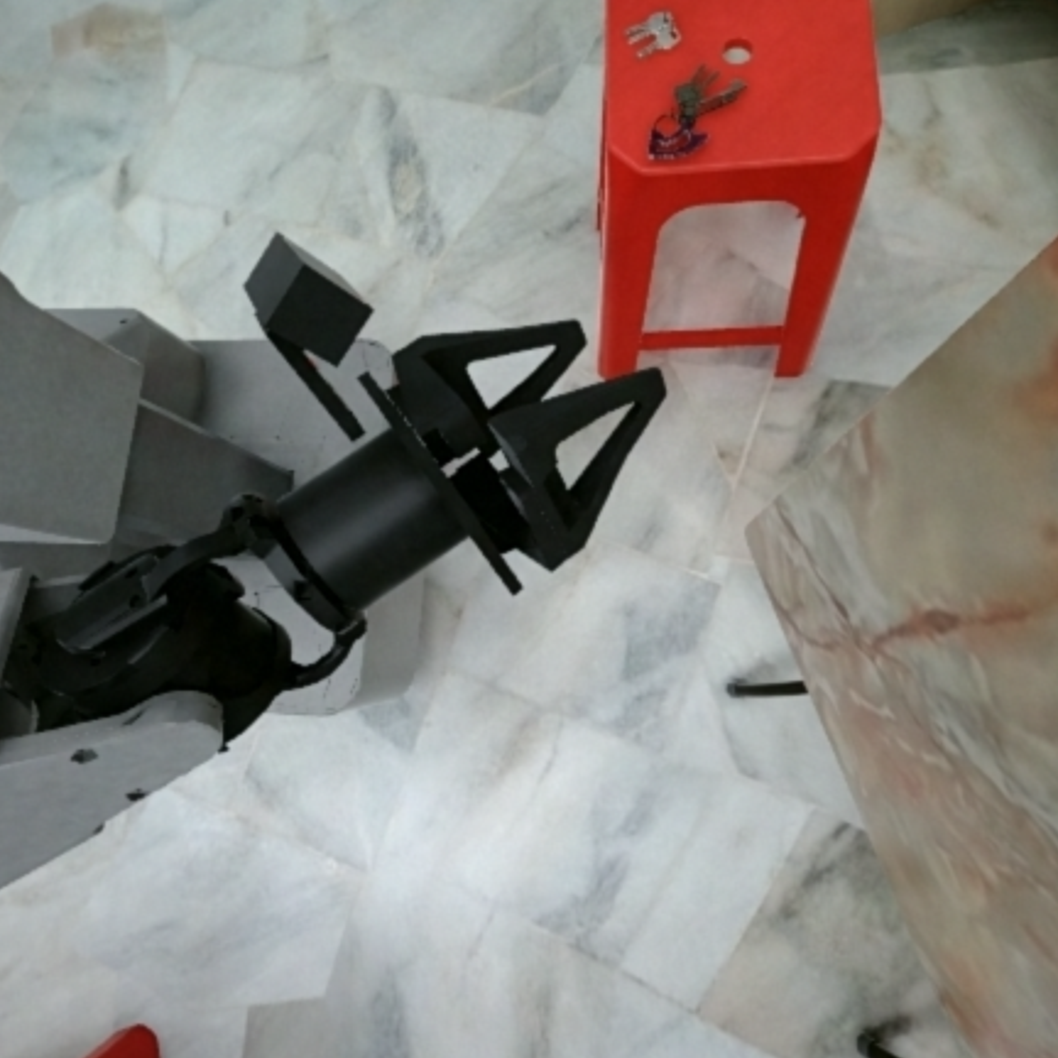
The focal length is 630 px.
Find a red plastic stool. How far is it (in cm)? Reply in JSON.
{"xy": [799, 99], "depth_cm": 64.3}
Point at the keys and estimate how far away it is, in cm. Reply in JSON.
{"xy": [694, 96], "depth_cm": 64.7}
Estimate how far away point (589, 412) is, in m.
0.233
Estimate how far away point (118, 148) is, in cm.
129.2
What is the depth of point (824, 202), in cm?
68.4
